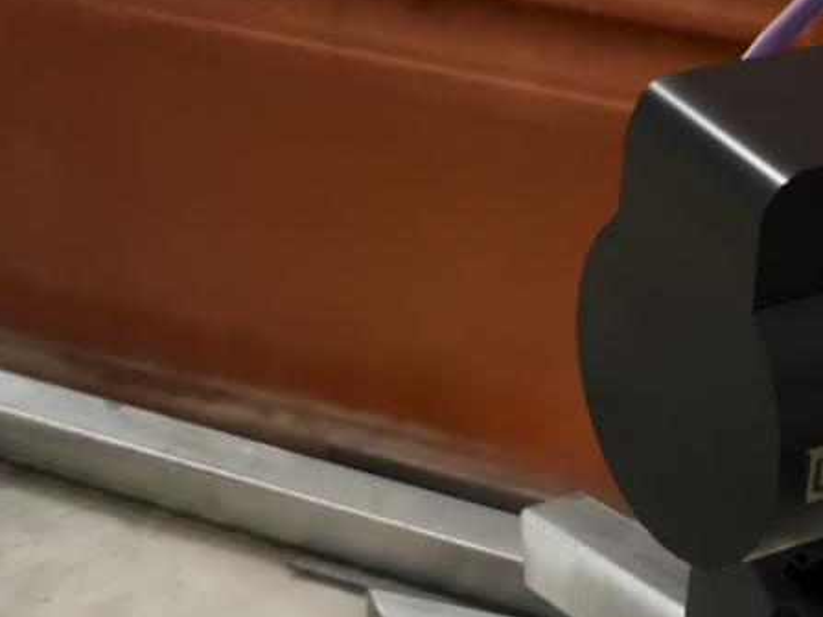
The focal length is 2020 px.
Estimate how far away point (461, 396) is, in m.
0.770
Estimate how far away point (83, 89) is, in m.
0.813
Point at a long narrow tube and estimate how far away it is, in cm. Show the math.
Pixel: (488, 540)
Edge pixels: (271, 533), (296, 453)
Size in the image = sqrt((296 - 271)^2 + (533 - 453)^2) = 84 px
Physical size ≈ 3.4 cm
Distance = focal length * physical size / size in the image = 2020 * 3.4 / 84 = 81.8 cm
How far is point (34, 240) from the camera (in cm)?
84.8
